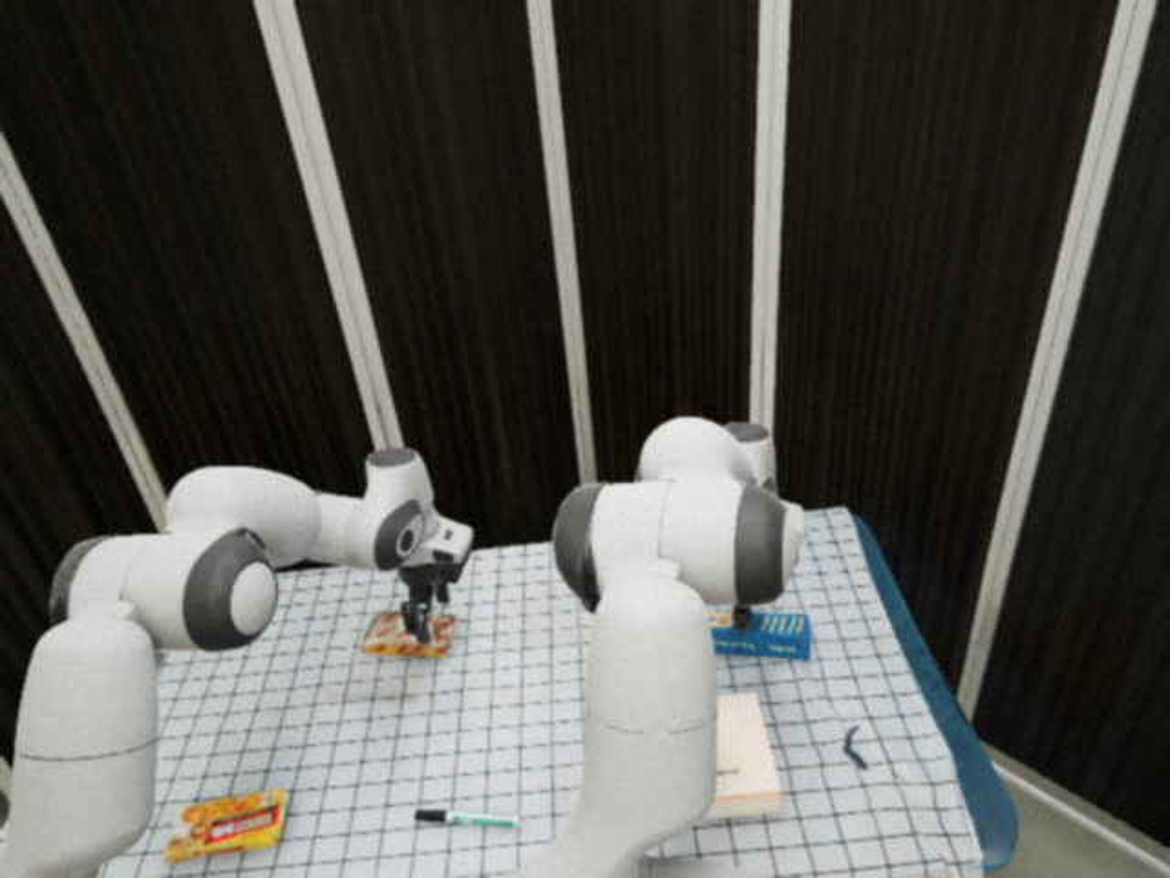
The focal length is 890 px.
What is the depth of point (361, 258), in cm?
163.9
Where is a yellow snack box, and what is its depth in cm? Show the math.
Location: (214, 829)
Opposite edges: (170, 836), (285, 814)
Size in pixels = √((285 − 170)² + (836 − 814)²) = 117 px
Actual size ≈ 15.7 cm
Depth = focal length × actual size / size in pixels = 890 × 15.7 / 117 = 119.4 cm
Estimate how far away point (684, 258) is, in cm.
178.5
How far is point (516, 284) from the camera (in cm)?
194.5
